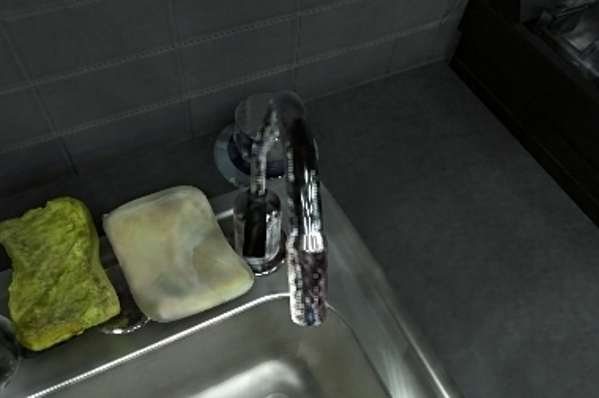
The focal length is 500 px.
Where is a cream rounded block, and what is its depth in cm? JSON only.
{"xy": [186, 261], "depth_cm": 32.5}
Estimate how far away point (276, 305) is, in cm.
36.7
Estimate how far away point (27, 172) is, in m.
0.38
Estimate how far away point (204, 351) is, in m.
0.38
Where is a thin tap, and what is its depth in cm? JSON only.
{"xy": [305, 178], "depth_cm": 12.6}
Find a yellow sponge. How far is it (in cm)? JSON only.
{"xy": [63, 243], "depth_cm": 34.2}
